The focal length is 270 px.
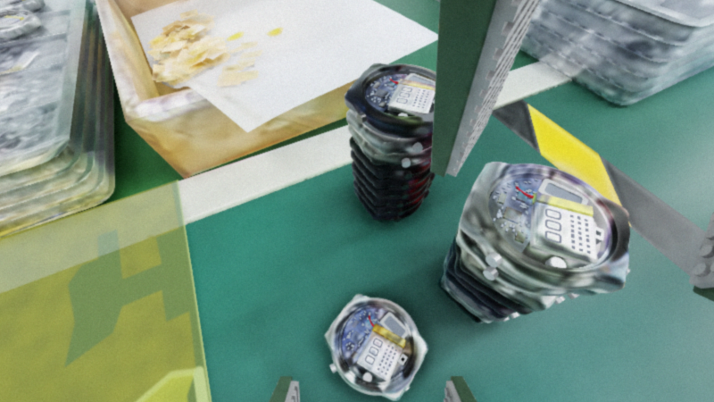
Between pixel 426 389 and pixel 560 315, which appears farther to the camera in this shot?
pixel 560 315

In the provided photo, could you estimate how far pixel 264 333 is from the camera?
0.465 ft

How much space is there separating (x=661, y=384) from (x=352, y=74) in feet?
0.78

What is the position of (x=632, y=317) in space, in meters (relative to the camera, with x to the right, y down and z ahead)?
(0.153, 0.066, 0.146)

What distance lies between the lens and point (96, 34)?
29.7 centimetres

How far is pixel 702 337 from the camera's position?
0.459ft

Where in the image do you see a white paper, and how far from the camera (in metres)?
[311,5], 0.262 metres

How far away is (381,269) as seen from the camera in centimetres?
16.4

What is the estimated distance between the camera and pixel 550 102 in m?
0.27

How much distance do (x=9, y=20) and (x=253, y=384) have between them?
37.1 centimetres

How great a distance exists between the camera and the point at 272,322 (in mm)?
145

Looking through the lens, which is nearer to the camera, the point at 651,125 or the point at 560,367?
the point at 560,367

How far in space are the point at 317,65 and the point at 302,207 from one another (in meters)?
0.10

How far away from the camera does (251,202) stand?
195 millimetres

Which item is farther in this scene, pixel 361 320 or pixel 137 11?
pixel 137 11

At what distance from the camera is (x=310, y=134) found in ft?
0.79

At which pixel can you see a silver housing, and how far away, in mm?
[387, 368], 123 mm

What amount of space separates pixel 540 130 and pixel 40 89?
0.39 meters

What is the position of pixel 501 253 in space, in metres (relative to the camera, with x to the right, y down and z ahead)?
(0.041, 0.016, 0.077)
